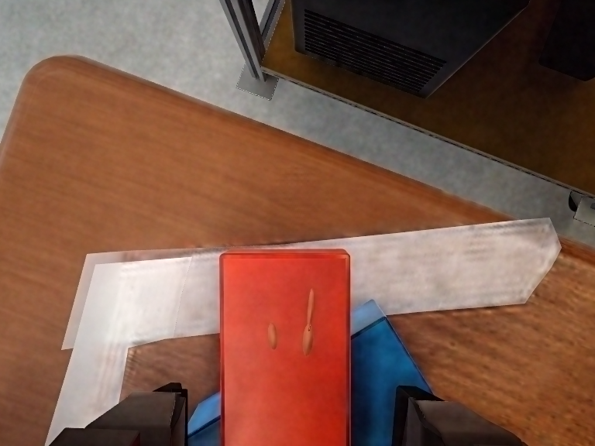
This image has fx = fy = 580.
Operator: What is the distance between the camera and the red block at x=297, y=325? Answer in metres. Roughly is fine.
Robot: 0.12 m.
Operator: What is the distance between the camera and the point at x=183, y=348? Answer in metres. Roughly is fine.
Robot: 0.17 m.
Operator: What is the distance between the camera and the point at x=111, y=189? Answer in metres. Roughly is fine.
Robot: 0.17 m.
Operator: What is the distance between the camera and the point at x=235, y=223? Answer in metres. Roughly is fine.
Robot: 0.17 m.
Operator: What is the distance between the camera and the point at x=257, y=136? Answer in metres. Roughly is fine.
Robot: 0.17 m.
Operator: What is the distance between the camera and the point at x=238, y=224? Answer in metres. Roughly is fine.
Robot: 0.17 m.
